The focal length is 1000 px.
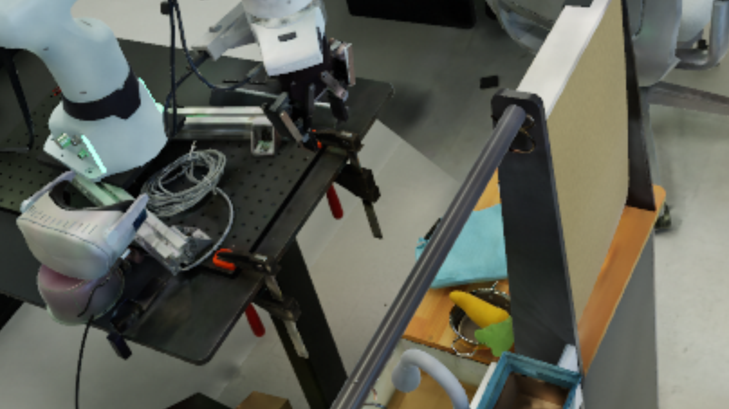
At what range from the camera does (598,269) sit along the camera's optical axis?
4.902 ft

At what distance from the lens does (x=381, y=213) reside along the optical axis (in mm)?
2497

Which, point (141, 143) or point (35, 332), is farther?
point (35, 332)

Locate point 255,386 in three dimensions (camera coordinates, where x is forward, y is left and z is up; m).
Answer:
(2.205, 0.241, -0.400)

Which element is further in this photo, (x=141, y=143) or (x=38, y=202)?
(x=141, y=143)

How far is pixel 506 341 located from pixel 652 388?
573 mm

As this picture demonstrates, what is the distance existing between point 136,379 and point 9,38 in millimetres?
1152

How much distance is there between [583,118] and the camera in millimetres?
1263

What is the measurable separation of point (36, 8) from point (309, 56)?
47.7 centimetres

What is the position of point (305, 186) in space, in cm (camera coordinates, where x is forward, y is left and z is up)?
(154.7, 9.2, 2.8)

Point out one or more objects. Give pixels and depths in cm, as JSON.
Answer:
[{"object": "gray faucet", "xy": [408, 373], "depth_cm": 125.5}, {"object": "yellow plush toy", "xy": [500, 321], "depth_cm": 142.1}]

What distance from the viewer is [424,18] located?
2997 millimetres

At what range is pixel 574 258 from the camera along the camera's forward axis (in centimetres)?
135.7

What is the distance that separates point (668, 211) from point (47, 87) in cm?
135.2

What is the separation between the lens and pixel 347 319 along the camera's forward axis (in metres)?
2.284

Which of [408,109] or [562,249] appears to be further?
[408,109]

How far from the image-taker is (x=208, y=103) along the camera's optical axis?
1.748m

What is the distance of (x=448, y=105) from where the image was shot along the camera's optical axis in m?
2.731
